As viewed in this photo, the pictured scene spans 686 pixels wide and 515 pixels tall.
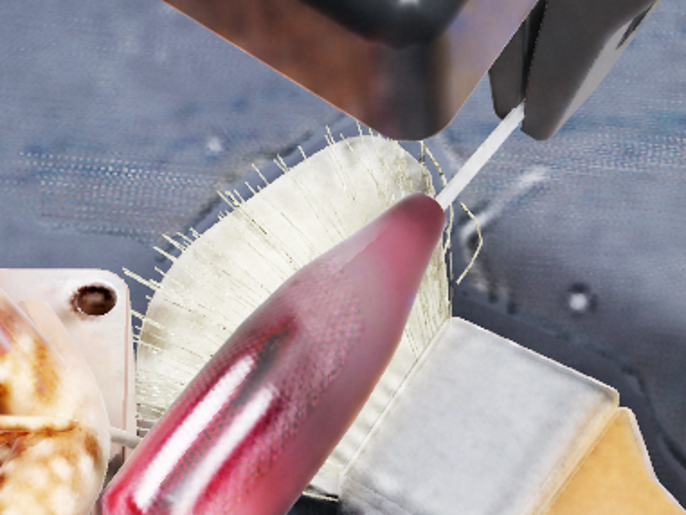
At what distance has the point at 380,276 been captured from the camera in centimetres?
26.5

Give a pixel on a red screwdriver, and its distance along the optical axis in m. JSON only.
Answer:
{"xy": [238, 434], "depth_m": 0.249}

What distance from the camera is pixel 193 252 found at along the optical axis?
37.1cm

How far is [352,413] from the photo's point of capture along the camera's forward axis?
26.0 centimetres

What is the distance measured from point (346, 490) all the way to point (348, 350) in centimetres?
9.1

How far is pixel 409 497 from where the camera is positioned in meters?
0.345

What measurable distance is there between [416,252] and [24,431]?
0.066 meters

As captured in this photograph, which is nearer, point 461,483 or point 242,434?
point 242,434

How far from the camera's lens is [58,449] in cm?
30.7

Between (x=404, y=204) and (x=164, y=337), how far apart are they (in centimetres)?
9.5

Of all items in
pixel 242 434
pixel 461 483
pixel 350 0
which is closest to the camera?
pixel 350 0

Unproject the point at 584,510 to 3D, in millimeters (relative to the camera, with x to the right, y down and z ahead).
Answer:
(35, 37, 348)

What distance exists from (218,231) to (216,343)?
2.1cm

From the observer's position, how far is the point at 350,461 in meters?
0.349

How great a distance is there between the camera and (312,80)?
0.166 meters

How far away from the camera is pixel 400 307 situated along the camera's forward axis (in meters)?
0.266

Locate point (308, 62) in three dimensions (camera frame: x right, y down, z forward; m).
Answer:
(-0.002, -0.014, 0.163)

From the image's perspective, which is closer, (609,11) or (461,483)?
(609,11)
